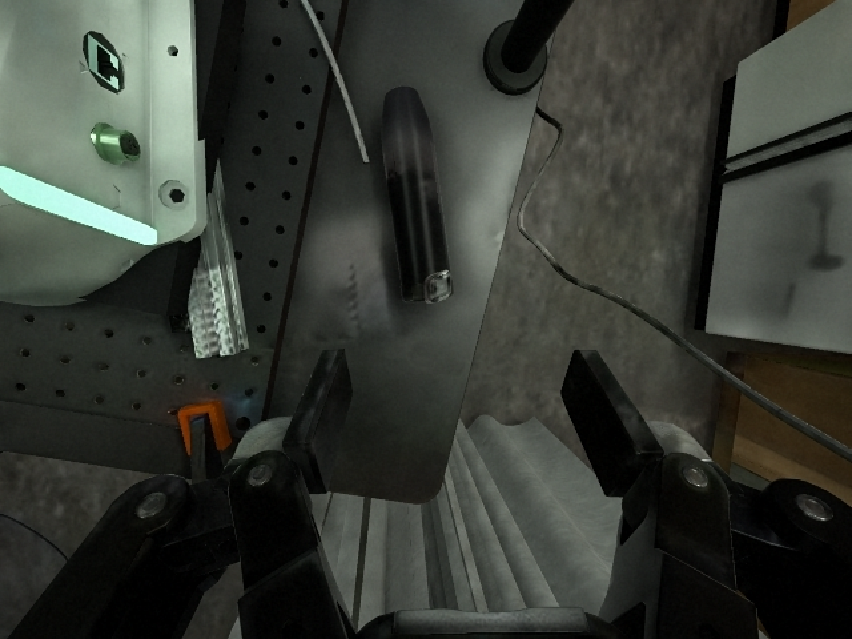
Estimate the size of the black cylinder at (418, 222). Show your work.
Actual size ~ 15.0 cm
Endpoints: (400, 86), (429, 301)
Apparent size = sqrt((429 - 400)**2 + (301 - 86)**2) = 217 px
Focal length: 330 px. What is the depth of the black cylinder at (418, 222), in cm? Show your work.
Depth = focal length * actual size / apparent size = 330 * 15.0 / 217 = 22.8 cm
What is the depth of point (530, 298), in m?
1.113
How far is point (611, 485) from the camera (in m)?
0.084
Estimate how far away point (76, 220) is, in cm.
14.5
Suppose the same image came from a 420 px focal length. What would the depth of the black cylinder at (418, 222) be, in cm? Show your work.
Depth = focal length * actual size / apparent size = 420 * 15.0 / 217 = 29.0 cm
